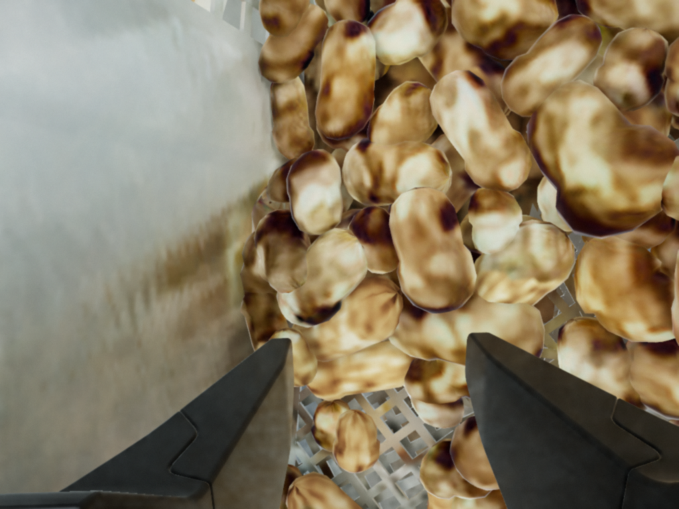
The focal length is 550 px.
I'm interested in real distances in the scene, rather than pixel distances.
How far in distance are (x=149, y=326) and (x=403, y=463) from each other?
0.294m

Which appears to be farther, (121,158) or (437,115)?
(437,115)

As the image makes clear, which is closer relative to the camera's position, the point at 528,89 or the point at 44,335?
the point at 44,335

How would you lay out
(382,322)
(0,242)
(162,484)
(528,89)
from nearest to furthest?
(162,484) → (0,242) → (528,89) → (382,322)

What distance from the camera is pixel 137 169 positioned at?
16.4 cm

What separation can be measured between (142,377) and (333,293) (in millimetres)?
69

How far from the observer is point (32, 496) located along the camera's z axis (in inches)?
1.43

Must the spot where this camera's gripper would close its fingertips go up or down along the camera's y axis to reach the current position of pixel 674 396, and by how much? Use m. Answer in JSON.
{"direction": "down", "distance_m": 0.026}

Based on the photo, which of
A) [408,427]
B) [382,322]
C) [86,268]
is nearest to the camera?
[86,268]

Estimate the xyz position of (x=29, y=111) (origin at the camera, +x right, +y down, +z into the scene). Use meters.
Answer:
(-0.073, -0.034, 0.129)

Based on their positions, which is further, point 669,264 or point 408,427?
point 408,427

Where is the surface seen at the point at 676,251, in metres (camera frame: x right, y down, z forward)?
(0.109, -0.001, 0.177)

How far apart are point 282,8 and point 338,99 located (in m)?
0.036

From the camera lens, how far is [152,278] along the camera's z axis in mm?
175

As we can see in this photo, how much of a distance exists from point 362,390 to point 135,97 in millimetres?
136

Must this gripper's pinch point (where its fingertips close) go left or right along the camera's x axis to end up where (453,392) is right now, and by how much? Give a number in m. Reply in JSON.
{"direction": "right", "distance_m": 0.034}

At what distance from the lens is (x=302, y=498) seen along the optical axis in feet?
0.779

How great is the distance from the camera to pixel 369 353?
21.7cm

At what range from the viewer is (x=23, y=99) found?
12.6cm

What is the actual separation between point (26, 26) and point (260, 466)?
111mm

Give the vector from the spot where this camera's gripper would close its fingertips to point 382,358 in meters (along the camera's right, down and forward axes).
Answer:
(0.009, 0.019, 0.104)

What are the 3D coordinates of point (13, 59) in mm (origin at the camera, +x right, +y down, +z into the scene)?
(-73, -43, 122)

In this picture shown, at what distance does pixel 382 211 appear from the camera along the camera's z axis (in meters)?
0.196

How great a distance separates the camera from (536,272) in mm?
183

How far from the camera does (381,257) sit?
0.628ft

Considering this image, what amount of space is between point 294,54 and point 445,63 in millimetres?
56

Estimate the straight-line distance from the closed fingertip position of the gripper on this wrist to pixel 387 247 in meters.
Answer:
0.085
